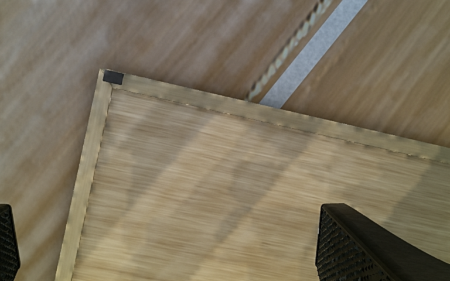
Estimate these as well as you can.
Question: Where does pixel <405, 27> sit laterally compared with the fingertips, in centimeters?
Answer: Approximately 13.4 cm right.

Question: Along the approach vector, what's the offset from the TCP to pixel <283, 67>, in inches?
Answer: Roughly 6.0 in.

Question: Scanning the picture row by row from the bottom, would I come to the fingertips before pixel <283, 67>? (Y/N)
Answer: Y.

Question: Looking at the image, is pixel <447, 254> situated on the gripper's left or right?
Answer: Right!

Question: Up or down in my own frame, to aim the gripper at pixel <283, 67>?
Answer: Shift up.

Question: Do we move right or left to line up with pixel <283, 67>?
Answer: Looks like right.

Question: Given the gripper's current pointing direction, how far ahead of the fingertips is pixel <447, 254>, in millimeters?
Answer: Something like 102 mm.

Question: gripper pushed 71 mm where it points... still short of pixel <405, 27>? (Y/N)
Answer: Y

